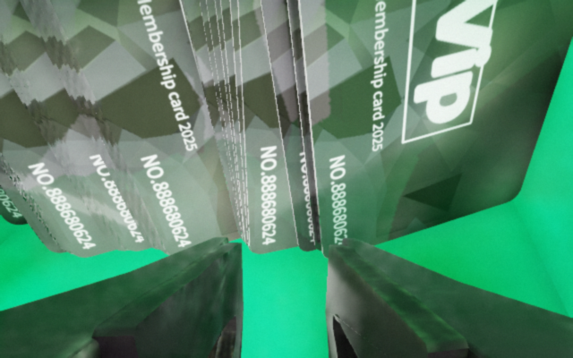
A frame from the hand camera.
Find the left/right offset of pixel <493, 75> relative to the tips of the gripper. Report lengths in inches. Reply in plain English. The side-to-side move that centers the gripper on pixel <493, 75> is 1.6 inches right.
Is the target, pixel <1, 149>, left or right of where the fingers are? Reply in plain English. In the photo, pixel <1, 149> is found to the left of the gripper.
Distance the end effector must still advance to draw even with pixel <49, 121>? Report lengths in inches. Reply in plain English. The fingertips would draw even with pixel <49, 121> after a forward move of 0.6 inches.
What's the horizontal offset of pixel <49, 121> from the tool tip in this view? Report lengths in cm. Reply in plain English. Relative to the jaws, the side-to-side position of pixel <49, 121> is 4.5 centimeters left.
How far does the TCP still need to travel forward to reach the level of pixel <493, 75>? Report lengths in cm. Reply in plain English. Looking down the gripper's axis, the fingertips are behind pixel <493, 75> by 1.7 centimeters.
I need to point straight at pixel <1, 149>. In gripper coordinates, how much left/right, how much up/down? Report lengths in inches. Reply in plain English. To line the gripper up with pixel <1, 149> in its own frame, it should move 2.3 inches left and 0.7 inches up.
